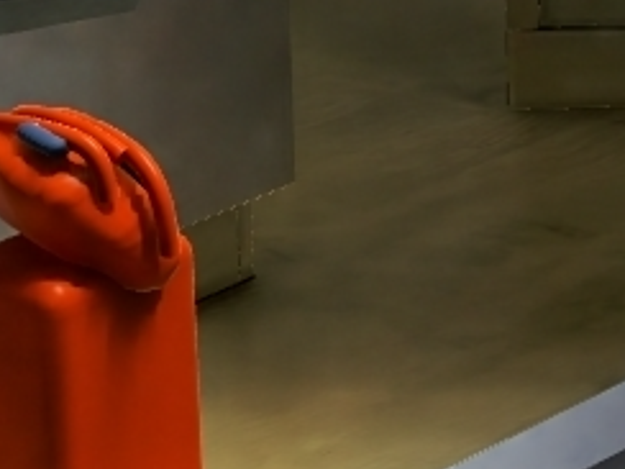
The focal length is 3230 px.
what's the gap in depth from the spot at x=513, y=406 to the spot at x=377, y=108 0.38 metres
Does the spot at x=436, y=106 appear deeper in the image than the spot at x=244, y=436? Yes
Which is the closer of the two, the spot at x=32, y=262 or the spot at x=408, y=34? The spot at x=32, y=262
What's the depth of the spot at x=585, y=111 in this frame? 1.56 metres
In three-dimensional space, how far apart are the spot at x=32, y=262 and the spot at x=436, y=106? 0.57 metres
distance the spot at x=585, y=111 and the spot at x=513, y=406 0.38 metres
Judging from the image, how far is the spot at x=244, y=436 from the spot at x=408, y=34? 0.56 metres
